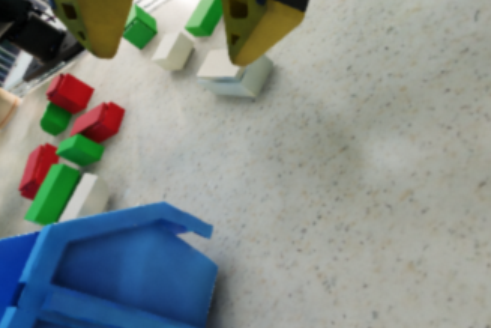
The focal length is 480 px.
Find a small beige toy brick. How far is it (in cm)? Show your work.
Position in the image: (179, 51)
Endpoints: (165, 69), (184, 34)
Apparent size = √((184 − 165)² + (69 − 34)²) = 40 px
Actual size ≈ 4.1 cm
Depth = focal length × actual size ÷ apparent size = 480 × 4.1 ÷ 40 = 49.2 cm
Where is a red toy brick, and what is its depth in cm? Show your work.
Position in the image: (110, 115)
Endpoints: (90, 110), (106, 138)
Apparent size = √((106 − 90)² + (138 − 110)²) = 32 px
Actual size ≈ 3.5 cm
Depth = focal length × actual size ÷ apparent size = 480 × 3.5 ÷ 32 = 52.5 cm
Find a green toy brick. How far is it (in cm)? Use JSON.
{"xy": [204, 17], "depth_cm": 47.3}
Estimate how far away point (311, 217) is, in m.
0.276
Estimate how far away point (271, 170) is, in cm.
31.9
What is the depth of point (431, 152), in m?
0.244
